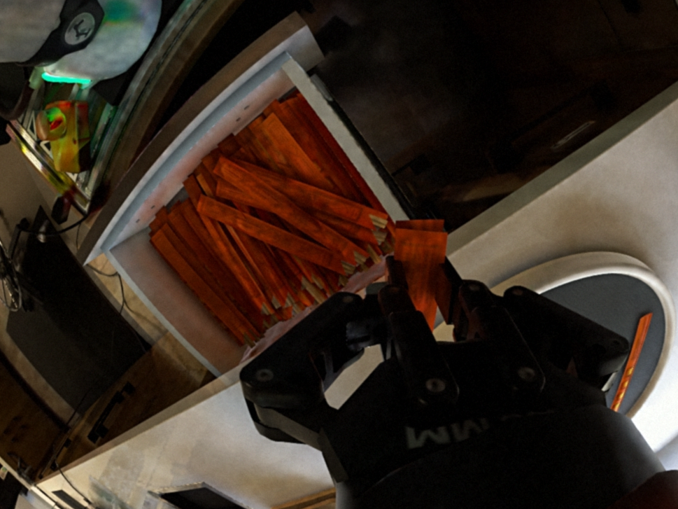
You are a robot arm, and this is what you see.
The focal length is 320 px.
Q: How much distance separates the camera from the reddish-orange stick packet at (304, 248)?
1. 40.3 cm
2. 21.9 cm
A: 1
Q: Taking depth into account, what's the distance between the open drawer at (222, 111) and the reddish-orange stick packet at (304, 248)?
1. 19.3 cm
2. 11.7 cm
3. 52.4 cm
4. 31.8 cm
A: 1
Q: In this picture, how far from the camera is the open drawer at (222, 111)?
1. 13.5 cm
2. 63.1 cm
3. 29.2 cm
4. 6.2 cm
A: 3
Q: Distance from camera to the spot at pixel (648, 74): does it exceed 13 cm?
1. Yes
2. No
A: 1
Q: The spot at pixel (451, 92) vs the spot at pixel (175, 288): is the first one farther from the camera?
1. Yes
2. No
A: 1
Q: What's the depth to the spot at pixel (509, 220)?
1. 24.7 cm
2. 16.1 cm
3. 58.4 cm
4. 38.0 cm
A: 1
